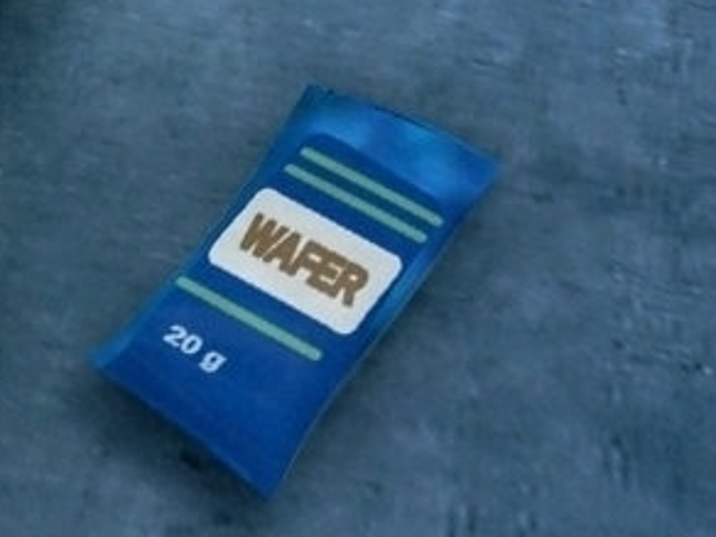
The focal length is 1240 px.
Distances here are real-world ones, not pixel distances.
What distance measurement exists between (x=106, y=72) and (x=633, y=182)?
17.1 centimetres

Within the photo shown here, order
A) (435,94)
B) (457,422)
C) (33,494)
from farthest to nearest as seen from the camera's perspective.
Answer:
(435,94) → (457,422) → (33,494)

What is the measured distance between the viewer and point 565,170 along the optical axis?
402mm

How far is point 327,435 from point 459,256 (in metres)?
0.074

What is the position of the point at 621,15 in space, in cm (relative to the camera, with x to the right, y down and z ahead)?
(9.1, -8.7, 44.3)

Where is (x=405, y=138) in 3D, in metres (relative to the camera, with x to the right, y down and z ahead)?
(0.014, -0.038, 0.371)

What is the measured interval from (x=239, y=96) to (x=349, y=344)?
0.105 m

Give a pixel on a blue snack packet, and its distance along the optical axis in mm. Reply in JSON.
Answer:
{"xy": [246, 317], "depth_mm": 326}

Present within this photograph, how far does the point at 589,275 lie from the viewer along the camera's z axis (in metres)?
0.382

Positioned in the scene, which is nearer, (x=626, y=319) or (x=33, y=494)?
(x=33, y=494)

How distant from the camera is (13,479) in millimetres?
315

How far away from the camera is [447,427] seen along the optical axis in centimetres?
34.6

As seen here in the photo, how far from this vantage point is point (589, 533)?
0.337 meters

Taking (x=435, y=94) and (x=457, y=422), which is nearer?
(x=457, y=422)

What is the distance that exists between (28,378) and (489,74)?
0.184m

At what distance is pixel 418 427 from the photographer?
0.344m

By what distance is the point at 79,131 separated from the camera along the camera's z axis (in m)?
0.377

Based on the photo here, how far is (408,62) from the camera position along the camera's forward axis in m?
0.415
